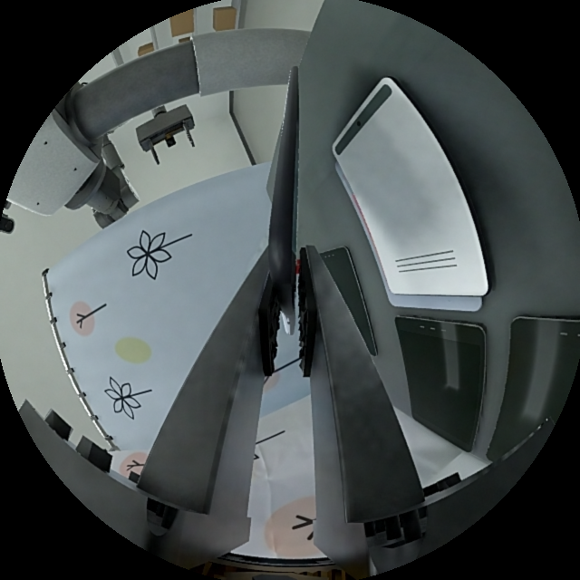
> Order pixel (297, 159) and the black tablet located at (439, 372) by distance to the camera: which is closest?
pixel (297, 159)
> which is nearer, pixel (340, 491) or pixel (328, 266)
pixel (340, 491)
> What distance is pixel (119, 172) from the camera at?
46.4 centimeters
